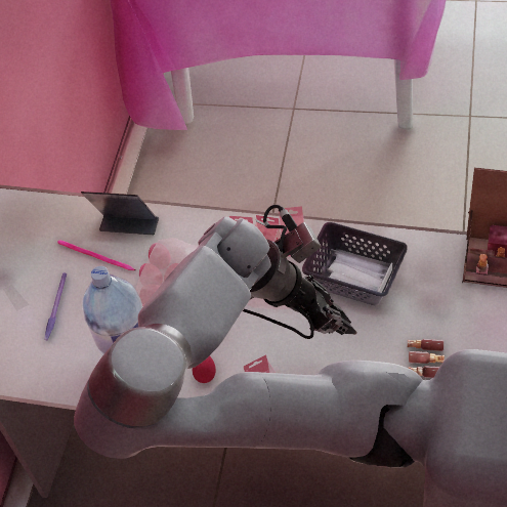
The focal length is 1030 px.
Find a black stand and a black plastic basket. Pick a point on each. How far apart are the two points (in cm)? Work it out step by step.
Black stand: pixel (123, 215), depth ≈ 196.5 cm
Black plastic basket: pixel (328, 229), depth ≈ 184.7 cm
Gap in the image plane ≈ 38.6 cm
Depth gap = 196.5 - 184.7 = 11.8 cm
Straight-line distance = sqrt(gap in the image plane^2 + depth gap^2) = sqrt(38.6^2 + 11.8^2) = 40.4 cm
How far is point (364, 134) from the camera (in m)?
3.11
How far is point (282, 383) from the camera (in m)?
1.19
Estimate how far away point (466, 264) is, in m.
1.80
